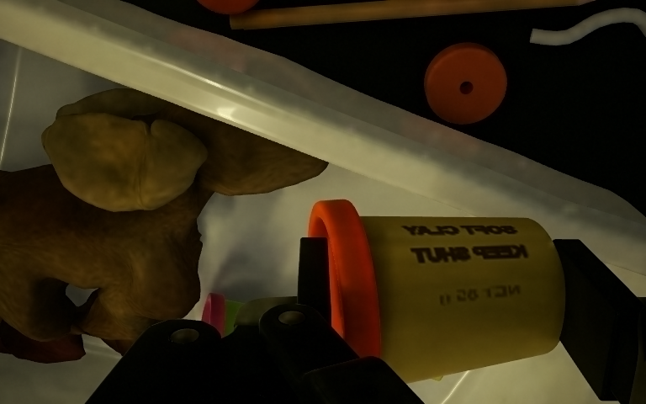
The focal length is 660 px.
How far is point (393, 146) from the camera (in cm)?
22.1
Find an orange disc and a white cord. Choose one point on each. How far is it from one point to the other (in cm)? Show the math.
Orange disc: pixel (488, 77), depth ≈ 29.7 cm
White cord: pixel (561, 39), depth ≈ 28.8 cm
Difference in the image plane ≈ 3.3 cm
Depth difference = 29.7 − 28.8 = 0.9 cm
Total distance = √(difference in the image plane² + depth difference²) = √(3.3² + 0.9²) = 3.4 cm
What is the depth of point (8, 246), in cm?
29.9
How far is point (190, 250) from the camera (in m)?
0.321
